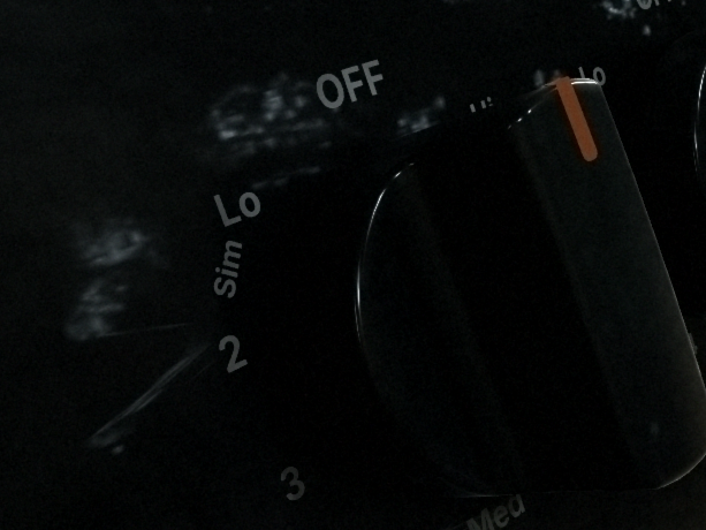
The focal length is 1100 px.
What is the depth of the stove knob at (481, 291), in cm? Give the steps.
True span: about 4.7 cm
Edge pixels: (424, 129), (552, 493)
Apparent span = sqrt((552 - 424)^2 + (493 - 129)^2) = 386 px
Distance from the camera = focal length * true span / apparent span = 1100 * 4.7 / 386 = 13.4 cm
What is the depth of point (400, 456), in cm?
13.3
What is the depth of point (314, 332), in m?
0.133
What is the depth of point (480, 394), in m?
0.136
